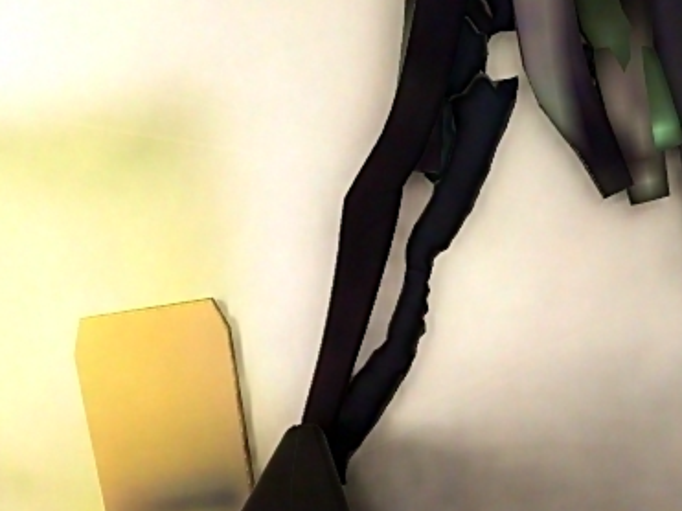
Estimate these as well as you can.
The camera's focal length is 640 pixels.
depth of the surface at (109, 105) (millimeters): 96
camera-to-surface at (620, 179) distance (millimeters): 89
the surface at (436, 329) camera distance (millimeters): 94
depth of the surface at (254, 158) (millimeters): 95
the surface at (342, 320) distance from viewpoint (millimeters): 90
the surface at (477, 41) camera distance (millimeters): 91
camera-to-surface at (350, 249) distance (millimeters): 89
